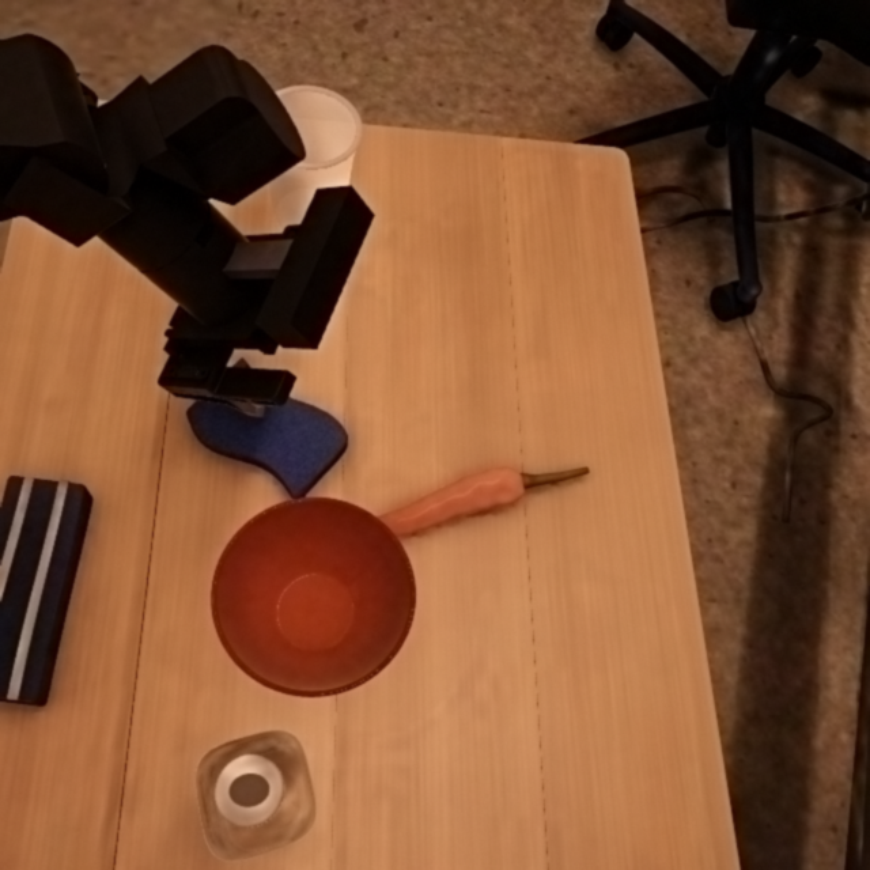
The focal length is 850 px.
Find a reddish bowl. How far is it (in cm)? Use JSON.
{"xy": [318, 570], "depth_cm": 66.4}
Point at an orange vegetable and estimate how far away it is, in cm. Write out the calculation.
Pixel: (510, 480)
Opposite edges: (476, 471), (487, 509)
Span in pixels = √((487 − 476)² + (509 − 471)²) = 40 px
Physical span ≈ 3.2 cm
Depth = focal length × physical span / span in pixels = 850 × 3.2 / 40 = 68.0 cm
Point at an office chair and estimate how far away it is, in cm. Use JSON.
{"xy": [730, 117], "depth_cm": 138.3}
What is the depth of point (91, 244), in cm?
76.8
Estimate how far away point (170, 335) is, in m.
0.535
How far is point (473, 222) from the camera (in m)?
0.838
